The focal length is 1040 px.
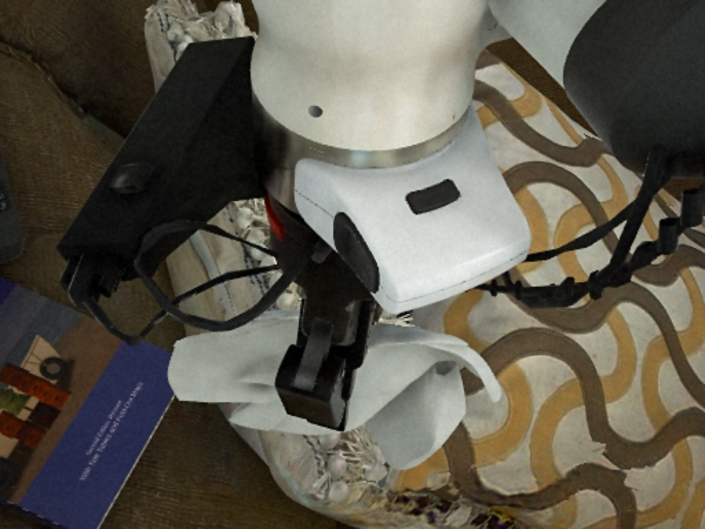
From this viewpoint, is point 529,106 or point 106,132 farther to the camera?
point 106,132

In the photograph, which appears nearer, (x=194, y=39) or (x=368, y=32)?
(x=368, y=32)

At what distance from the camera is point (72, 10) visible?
0.985 m

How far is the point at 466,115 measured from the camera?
0.410 meters

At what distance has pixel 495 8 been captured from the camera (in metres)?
0.390

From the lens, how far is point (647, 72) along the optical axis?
1.049ft

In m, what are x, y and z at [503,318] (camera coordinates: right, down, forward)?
(0.117, 0.042, 0.805)

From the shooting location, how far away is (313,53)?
0.357m

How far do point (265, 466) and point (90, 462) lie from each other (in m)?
0.211

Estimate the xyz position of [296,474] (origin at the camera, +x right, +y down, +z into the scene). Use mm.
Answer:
(-37, 140, 691)

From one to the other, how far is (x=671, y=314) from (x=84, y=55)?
598mm

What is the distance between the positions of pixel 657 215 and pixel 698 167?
643 millimetres

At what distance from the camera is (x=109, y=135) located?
3.362 feet

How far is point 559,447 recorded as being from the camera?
79.5cm

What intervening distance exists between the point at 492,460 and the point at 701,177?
448 mm

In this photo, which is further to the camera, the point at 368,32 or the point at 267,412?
the point at 267,412

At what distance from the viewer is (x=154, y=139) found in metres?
0.450
